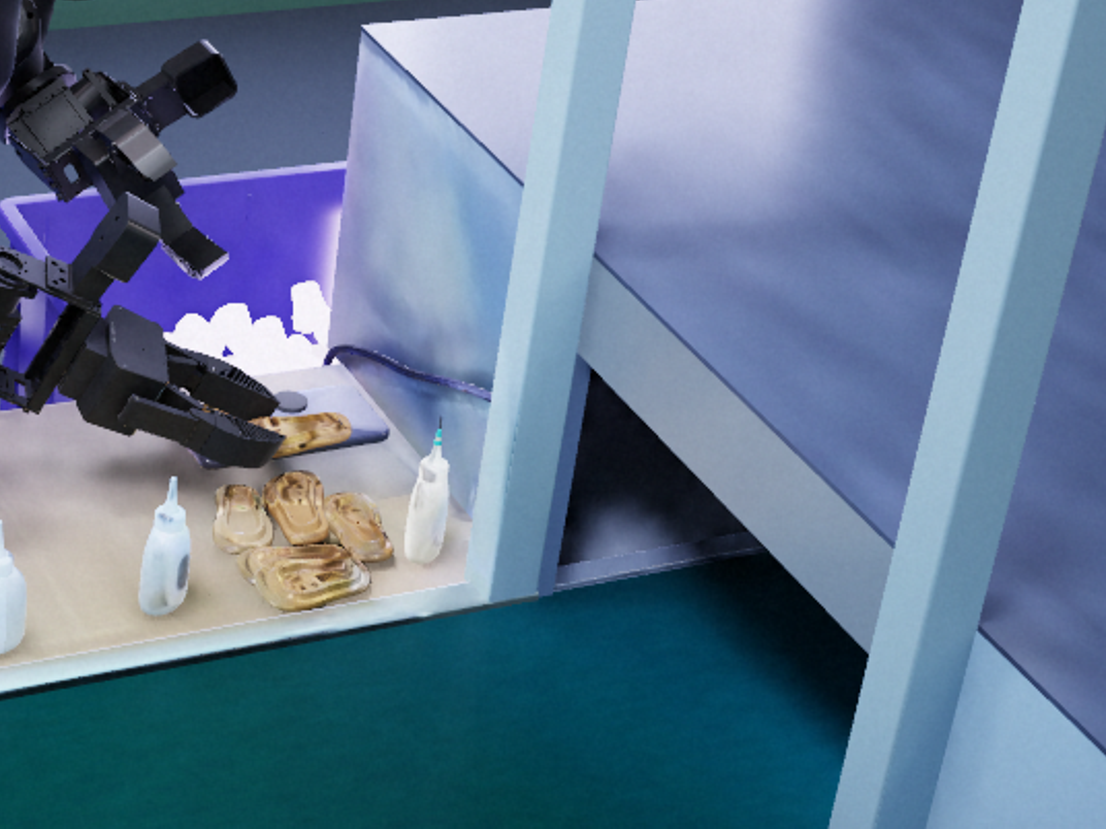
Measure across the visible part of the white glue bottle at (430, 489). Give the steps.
Physical size ≈ 11.4 cm
Opposite edges: (420, 564), (441, 416)
Size in pixels = √((441 - 420)² + (564 - 416)²) = 149 px
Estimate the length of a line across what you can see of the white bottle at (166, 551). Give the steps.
Physical size ≈ 10.0 cm
Opposite edges: (159, 614), (176, 478)
Size in pixels = √((176 - 159)² + (614 - 478)²) = 137 px
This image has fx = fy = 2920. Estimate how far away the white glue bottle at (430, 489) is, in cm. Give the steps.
Distance = focal length · physical size / size in pixels = 2920 · 11.4 / 149 = 223.4 cm
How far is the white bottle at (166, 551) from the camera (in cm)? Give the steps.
Distance = focal length · physical size / size in pixels = 2920 · 10.0 / 137 = 213.1 cm
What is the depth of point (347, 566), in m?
2.088
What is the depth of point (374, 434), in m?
2.261
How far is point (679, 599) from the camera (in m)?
2.128
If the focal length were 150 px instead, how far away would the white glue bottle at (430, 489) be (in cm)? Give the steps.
Distance = focal length · physical size / size in pixels = 150 · 11.4 / 149 = 11.5 cm
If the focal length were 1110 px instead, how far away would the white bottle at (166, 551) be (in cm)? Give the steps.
Distance = focal length · physical size / size in pixels = 1110 · 10.0 / 137 = 81.0 cm
